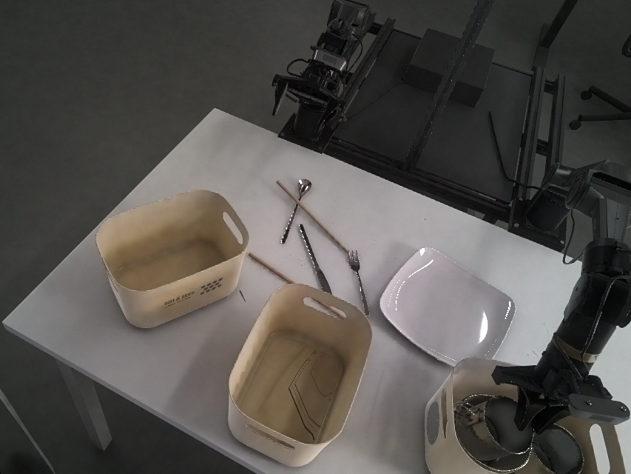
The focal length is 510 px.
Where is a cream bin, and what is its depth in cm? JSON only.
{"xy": [187, 238], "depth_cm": 103.8}
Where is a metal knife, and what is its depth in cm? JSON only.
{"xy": [325, 289], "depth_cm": 101.8}
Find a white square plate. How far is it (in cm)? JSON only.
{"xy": [473, 326], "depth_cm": 100.1}
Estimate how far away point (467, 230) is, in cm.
117.4
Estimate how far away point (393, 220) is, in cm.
116.7
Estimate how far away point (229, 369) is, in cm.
89.1
